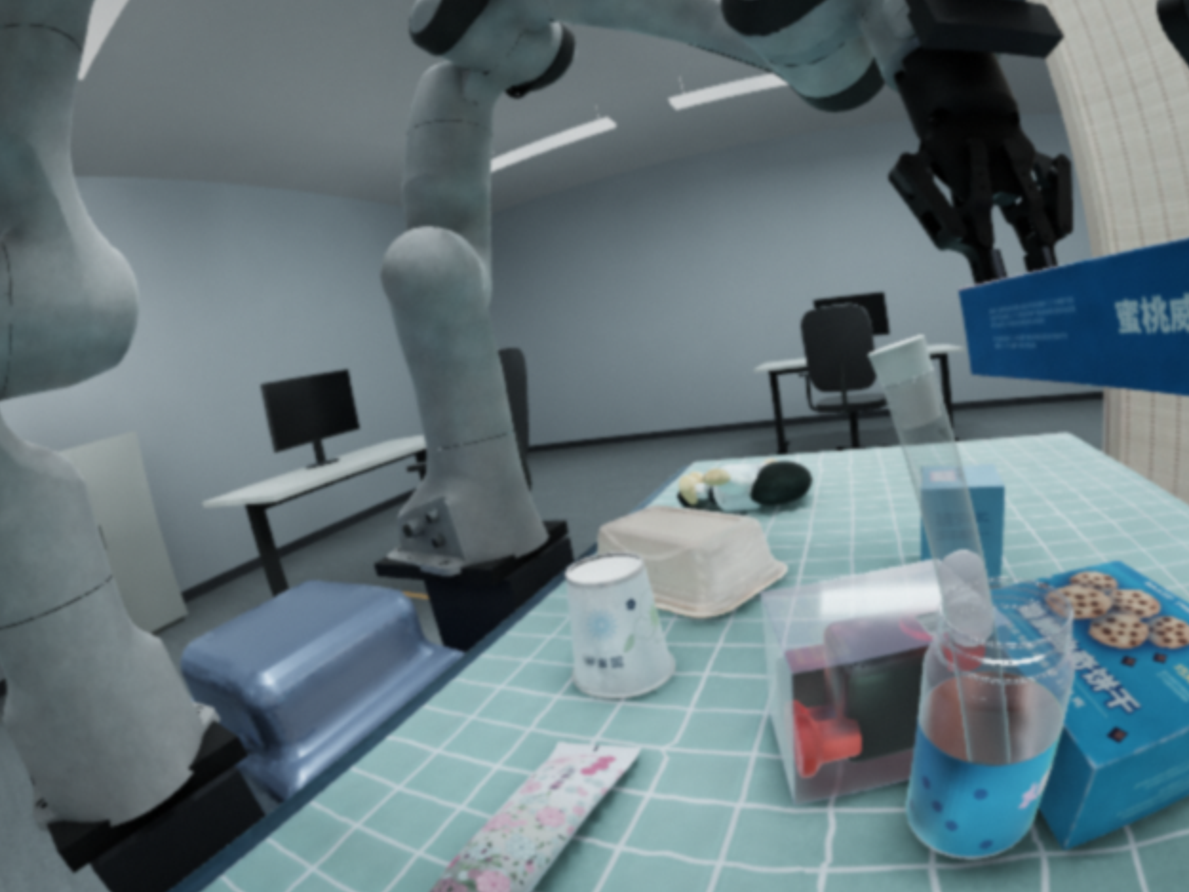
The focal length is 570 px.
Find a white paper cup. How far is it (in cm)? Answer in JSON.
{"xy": [611, 607], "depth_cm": 34.9}
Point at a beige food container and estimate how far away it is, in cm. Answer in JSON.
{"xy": [682, 558], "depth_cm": 46.5}
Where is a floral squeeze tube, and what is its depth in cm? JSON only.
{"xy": [495, 875], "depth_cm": 18.7}
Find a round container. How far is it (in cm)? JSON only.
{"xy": [1009, 693], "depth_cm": 15.1}
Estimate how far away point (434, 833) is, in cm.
24.5
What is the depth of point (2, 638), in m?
0.184
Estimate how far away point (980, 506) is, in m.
0.378
